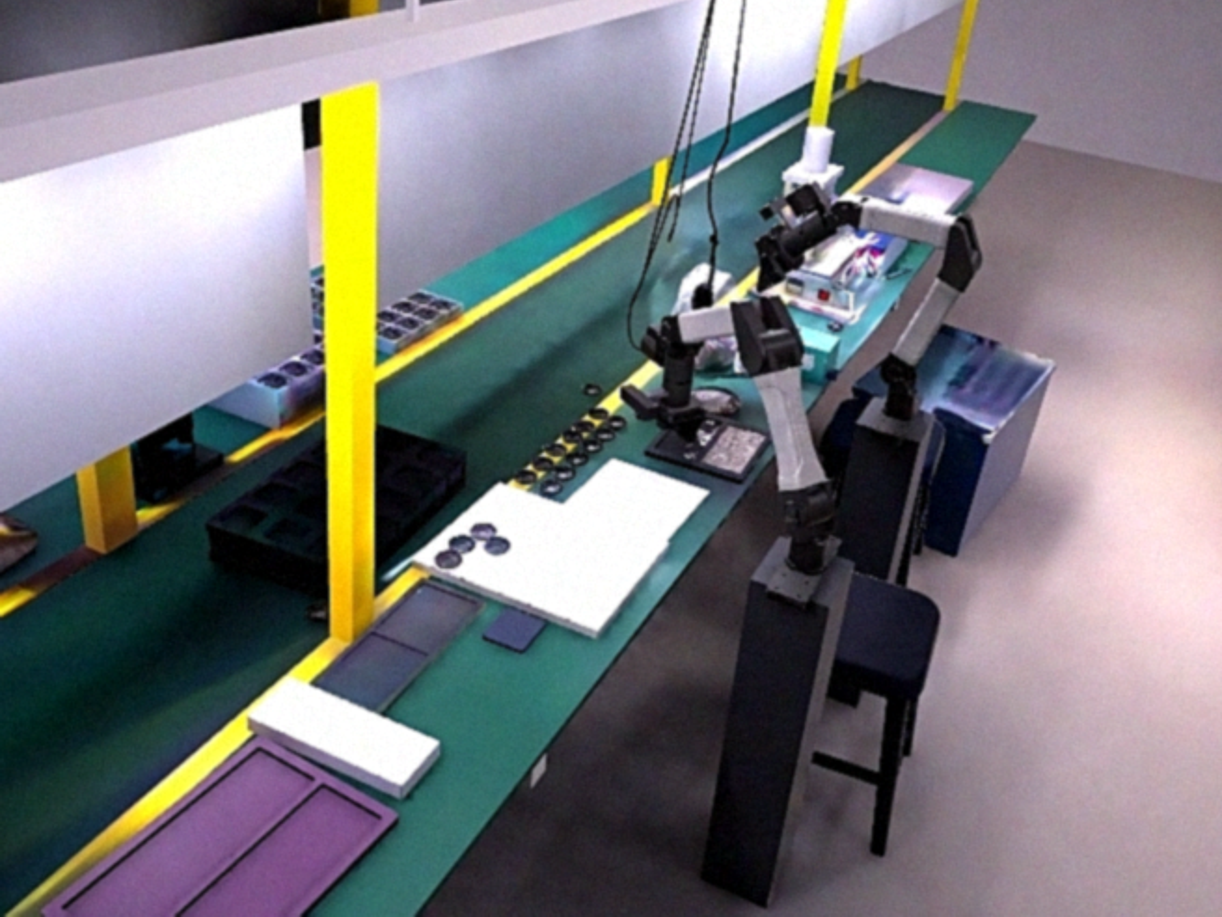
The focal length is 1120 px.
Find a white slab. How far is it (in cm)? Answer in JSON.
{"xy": [602, 569], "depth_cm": 180.6}
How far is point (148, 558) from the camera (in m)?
1.731
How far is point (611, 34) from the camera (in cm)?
190.4
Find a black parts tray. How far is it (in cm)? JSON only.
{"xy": [671, 448], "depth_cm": 218.3}
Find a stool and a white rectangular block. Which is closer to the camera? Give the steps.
Stool: pixel (889, 612), depth ~ 229.9 cm
White rectangular block: pixel (338, 733), depth ~ 143.6 cm
Comparison: 143.6 < 229.9
Closer: white rectangular block
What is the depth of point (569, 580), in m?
1.772
